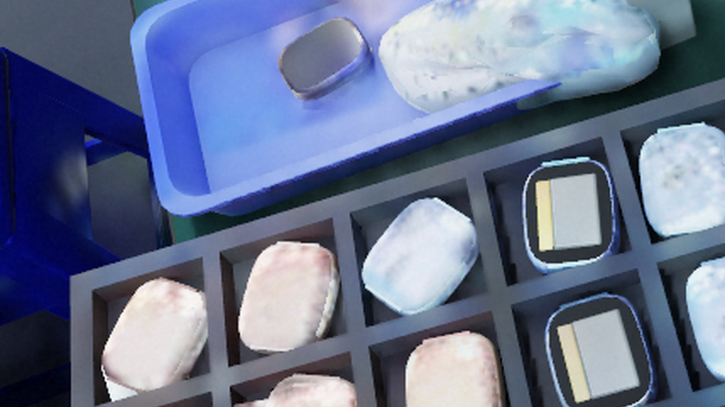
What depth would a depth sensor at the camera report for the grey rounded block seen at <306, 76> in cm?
75.6
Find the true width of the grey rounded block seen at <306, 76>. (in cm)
5.6
